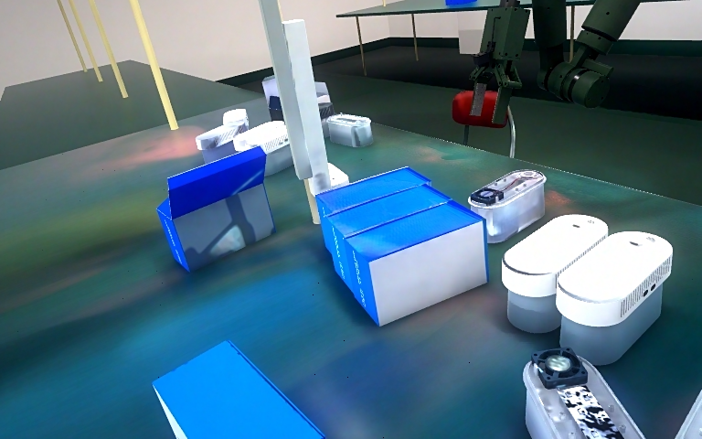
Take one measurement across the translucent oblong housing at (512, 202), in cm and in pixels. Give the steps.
True size ≈ 9.6 cm
Edges: (500, 177), (525, 227)
Apparent size = √((525 − 500)² + (227 − 177)²) = 56 px
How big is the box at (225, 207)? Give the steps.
True size ≈ 18.9 cm
Edges: (164, 230), (265, 193)
Apparent size = √((265 − 164)² + (230 − 193)²) = 108 px
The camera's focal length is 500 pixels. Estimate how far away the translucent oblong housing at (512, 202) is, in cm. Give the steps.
Distance = focal length × true size ÷ apparent size = 500 × 9.6 ÷ 56 = 85.7 cm
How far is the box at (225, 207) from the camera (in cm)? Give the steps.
Distance = focal length × true size ÷ apparent size = 500 × 18.9 ÷ 108 = 87.5 cm
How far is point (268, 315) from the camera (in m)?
0.725
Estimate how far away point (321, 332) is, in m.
0.672
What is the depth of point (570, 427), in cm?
41.0
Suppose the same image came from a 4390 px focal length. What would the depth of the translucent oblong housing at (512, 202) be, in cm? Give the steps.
Distance = focal length × true size ÷ apparent size = 4390 × 9.6 ÷ 56 = 752.6 cm
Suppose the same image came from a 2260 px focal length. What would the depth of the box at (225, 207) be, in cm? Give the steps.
Distance = focal length × true size ÷ apparent size = 2260 × 18.9 ÷ 108 = 395.5 cm
